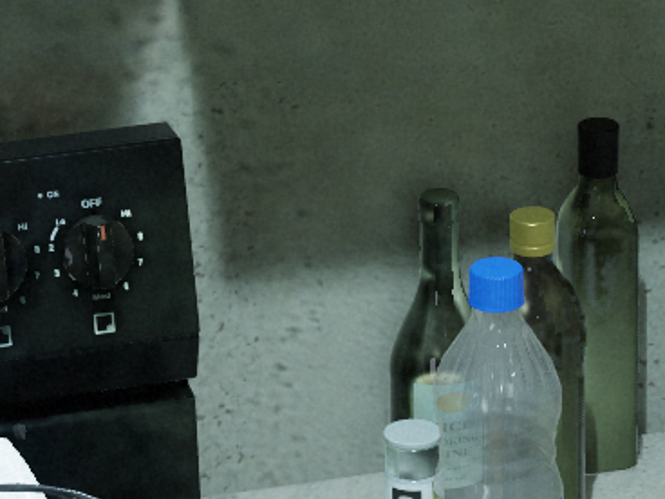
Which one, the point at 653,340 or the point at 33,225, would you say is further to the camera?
the point at 653,340

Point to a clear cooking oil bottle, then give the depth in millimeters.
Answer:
(496, 405), 3470 millimeters

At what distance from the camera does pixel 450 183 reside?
3732mm

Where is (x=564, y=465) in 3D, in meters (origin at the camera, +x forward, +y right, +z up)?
(3.663, 0.167, -0.155)

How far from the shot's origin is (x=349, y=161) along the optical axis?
3703 mm

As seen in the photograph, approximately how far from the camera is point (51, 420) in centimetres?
358.8

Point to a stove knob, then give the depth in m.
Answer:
(100, 264), 3.512 m

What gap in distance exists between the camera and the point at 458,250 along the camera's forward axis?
3694mm

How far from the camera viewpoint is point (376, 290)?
3.750 meters

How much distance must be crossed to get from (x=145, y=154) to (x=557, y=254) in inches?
14.83

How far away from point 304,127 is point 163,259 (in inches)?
7.43

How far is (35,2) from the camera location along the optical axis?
3.589 m

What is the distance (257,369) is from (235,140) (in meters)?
0.184

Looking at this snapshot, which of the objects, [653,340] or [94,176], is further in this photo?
[653,340]

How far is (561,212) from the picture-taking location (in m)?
3.744

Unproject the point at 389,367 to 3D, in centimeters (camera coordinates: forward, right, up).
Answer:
(373.1, 4.2, -8.6)

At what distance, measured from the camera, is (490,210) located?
3.749m

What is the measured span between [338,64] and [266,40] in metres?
0.058
